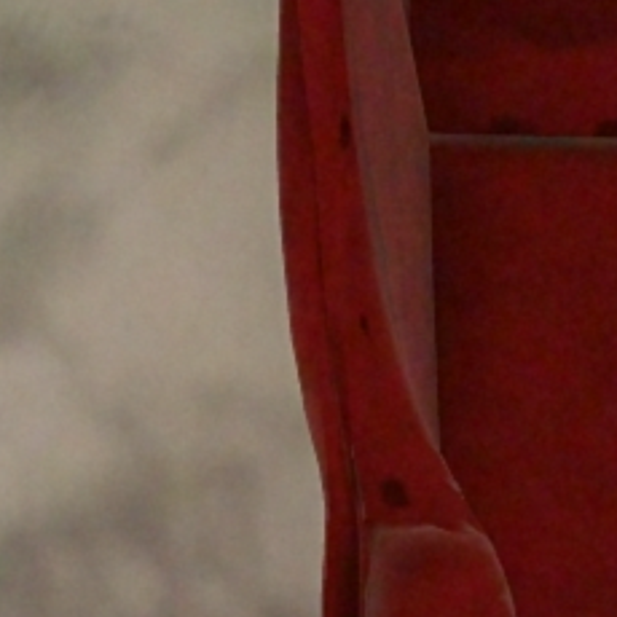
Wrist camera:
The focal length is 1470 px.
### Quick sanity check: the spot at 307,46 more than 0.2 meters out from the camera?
no

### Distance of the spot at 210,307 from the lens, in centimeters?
About 20.1 centimeters from the camera.

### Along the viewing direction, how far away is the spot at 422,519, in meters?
About 0.091 meters from the camera.

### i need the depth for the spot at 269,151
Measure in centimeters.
Approximately 20.4 centimeters.

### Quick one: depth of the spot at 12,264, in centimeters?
About 21.5 centimeters.

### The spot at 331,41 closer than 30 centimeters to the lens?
yes

